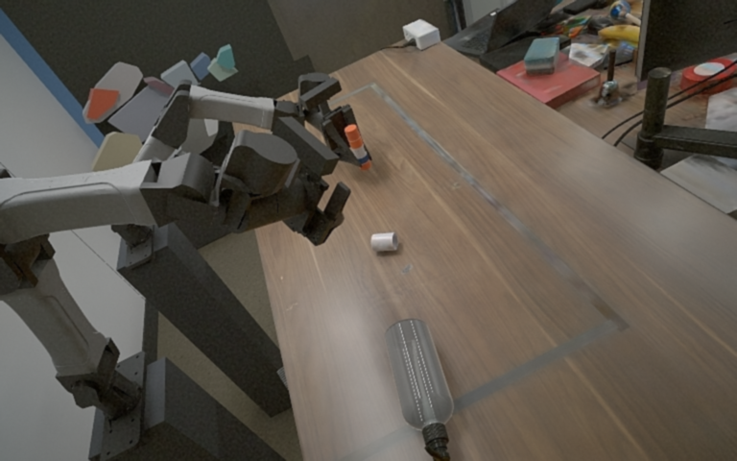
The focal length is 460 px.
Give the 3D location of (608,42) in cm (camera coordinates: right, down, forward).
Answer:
(67.8, -52.9, 129.7)

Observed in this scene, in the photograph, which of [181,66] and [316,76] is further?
[181,66]

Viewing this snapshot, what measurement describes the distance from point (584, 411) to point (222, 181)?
0.524 m

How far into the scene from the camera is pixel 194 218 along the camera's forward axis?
0.526 metres

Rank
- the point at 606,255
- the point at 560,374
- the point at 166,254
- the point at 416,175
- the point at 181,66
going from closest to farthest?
1. the point at 560,374
2. the point at 606,255
3. the point at 416,175
4. the point at 166,254
5. the point at 181,66

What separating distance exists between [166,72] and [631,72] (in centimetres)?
202.5

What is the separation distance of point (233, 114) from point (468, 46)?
0.882 m

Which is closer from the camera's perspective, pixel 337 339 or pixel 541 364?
pixel 541 364

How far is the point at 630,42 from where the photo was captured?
49.68 inches

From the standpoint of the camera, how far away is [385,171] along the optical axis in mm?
1081

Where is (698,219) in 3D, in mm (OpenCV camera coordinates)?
(518, -17, 723)

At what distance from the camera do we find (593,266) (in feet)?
2.371

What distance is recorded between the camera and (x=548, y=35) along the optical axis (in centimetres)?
141.3

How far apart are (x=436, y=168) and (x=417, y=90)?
0.382m

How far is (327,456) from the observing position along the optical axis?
2.110ft

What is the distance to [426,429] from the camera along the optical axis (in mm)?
577

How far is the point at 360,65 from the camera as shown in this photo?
1559 millimetres
